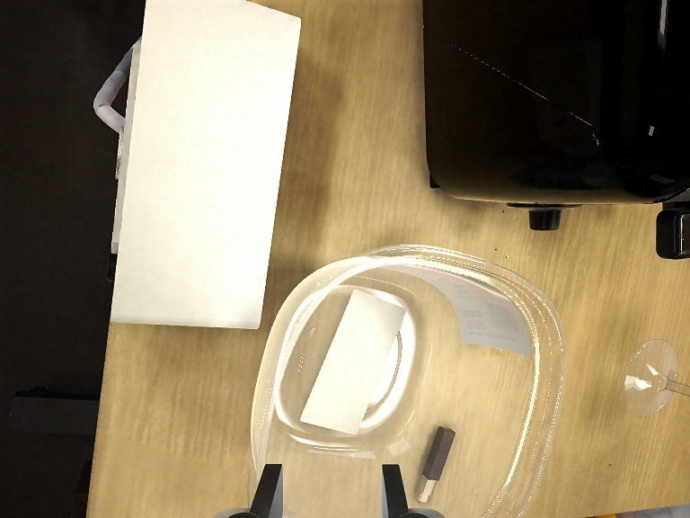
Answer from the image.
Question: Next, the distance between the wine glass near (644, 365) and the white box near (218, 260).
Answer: 42.6 centimeters

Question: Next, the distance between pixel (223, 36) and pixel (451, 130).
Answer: 14.9 centimeters

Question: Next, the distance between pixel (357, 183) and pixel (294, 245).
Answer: 6.3 centimeters

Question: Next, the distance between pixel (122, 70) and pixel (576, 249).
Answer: 38.6 centimeters

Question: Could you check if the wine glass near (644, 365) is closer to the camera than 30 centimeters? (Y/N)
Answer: N

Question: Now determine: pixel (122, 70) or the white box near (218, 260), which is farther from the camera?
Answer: pixel (122, 70)

